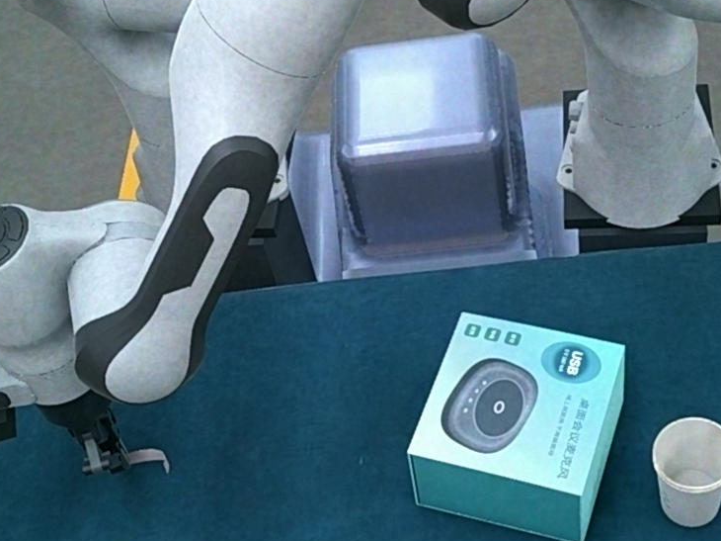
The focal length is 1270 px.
1. The spot at (x=517, y=433) and the teal box @ (x=523, y=392): distance? (in cm) Round it.
4cm
2. The spot at (x=371, y=127) and the white cylindrical container @ (x=701, y=467): distance? (in cm) Round it.
57cm
3. The spot at (x=620, y=91) and the spot at (x=719, y=179): distance? (in cm) Round it.
21cm
4. The spot at (x=504, y=196) and the spot at (x=691, y=476): distance? (in cm) Round it.
48cm
5. How far does the camera sit from the spot at (x=371, y=127)? (in cm) Round it.
152cm
6. what is distance of the white cylindrical container @ (x=701, y=467) to the camera
(in cm) Round it.
119cm
7. Along the viewing direction, how far away is the teal box @ (x=523, y=392)? (in cm) Round it.
118cm
8. How far into the scene is the spot at (x=719, y=179), counting from the camera? (in cm) Round it.
140cm
